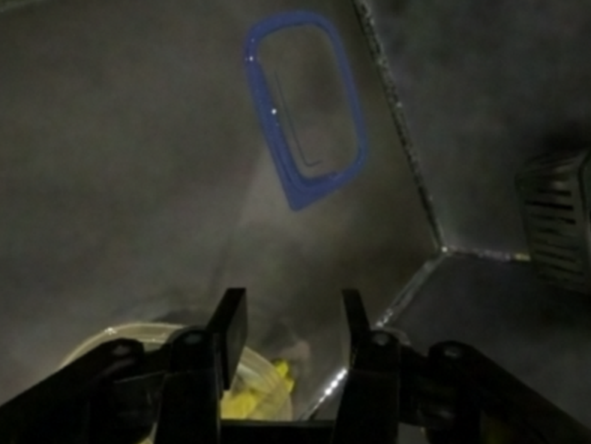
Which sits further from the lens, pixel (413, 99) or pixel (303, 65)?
Pixel (413, 99)

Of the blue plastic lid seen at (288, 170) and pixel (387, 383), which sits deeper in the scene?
The blue plastic lid seen at (288, 170)

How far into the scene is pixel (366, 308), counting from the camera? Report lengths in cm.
42.9 cm

